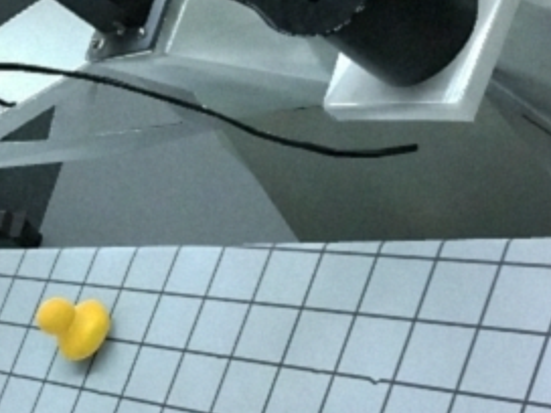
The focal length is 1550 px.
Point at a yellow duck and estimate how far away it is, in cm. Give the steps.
Position in the image: (92, 322)
Edge pixels: (51, 299), (99, 347)
Size in the image = √((99 - 51)² + (347 - 299)²) = 68 px
True size ≈ 4.9 cm
Distance = focal length × true size / size in the image = 1550 × 4.9 / 68 = 111.7 cm
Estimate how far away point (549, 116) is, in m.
1.220
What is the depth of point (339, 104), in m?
0.949
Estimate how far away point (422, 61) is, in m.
0.890
